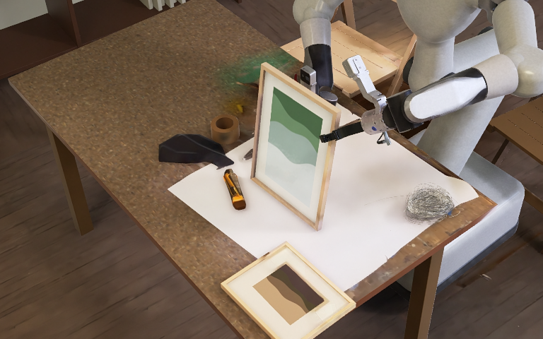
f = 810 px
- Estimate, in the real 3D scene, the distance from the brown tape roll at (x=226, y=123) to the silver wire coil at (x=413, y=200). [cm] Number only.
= 63
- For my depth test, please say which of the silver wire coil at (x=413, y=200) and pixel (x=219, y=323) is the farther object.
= pixel (x=219, y=323)
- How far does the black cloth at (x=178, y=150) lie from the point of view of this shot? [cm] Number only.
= 241
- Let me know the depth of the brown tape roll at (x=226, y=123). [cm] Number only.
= 247
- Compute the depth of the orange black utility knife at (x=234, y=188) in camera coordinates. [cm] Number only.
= 228
